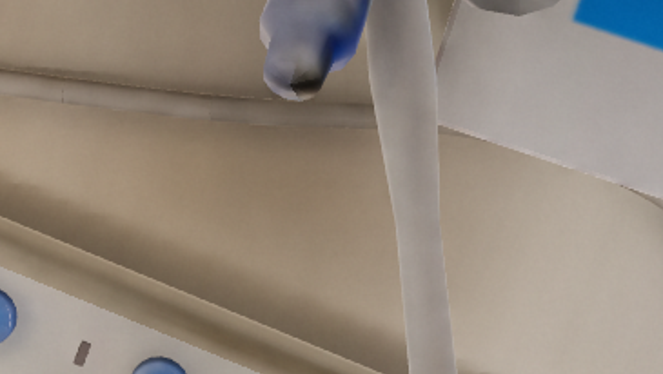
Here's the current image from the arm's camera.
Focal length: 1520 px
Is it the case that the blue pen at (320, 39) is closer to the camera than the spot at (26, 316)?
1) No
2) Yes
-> 2
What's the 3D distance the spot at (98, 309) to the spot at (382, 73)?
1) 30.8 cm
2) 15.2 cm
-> 2
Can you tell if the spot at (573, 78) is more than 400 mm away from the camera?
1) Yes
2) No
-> 2
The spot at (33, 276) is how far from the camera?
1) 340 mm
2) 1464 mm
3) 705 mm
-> 1
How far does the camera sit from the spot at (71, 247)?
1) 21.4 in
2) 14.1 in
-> 2
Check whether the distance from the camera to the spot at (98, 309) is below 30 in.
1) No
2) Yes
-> 2
